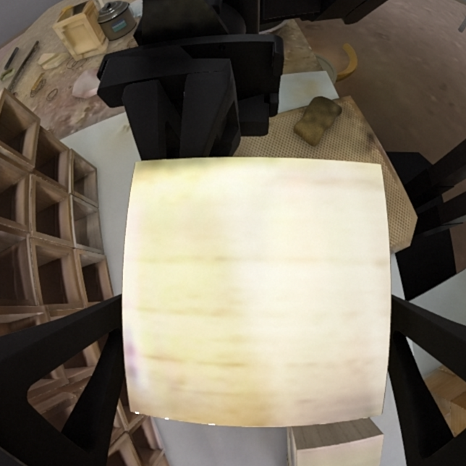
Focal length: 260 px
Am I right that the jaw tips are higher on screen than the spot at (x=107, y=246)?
no
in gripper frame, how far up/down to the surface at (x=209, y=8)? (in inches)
up 4.8
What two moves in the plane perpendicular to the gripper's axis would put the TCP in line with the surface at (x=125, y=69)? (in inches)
left 2.6 / up 3.9
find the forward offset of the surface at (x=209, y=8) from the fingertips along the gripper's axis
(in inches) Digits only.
1.8
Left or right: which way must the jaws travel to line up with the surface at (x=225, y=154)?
left
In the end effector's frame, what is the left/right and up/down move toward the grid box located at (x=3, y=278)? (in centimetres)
left 32.0 / down 7.0
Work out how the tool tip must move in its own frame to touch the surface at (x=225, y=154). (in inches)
left 0.8 / up 1.8 / forward 3.1
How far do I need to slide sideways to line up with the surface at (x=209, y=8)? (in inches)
left 0.8
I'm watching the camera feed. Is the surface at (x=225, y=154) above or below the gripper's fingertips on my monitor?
above
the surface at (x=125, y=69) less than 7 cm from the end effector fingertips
no
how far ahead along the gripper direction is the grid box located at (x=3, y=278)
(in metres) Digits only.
0.087
